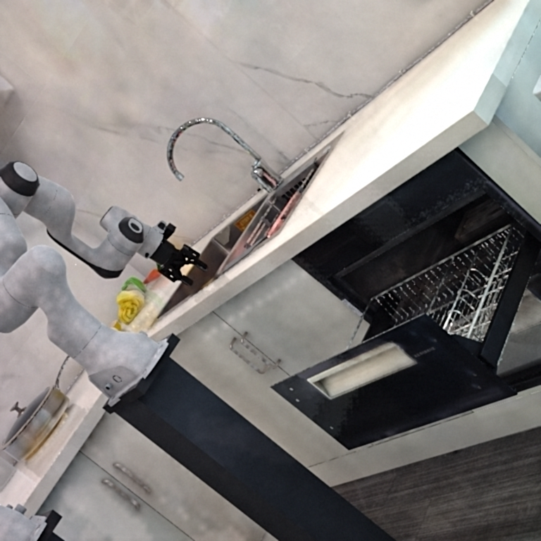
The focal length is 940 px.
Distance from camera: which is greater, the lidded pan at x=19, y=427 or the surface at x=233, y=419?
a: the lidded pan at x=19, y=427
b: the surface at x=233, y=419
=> a
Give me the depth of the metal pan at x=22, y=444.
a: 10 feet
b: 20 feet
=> a
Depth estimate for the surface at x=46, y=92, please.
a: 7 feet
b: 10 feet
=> b
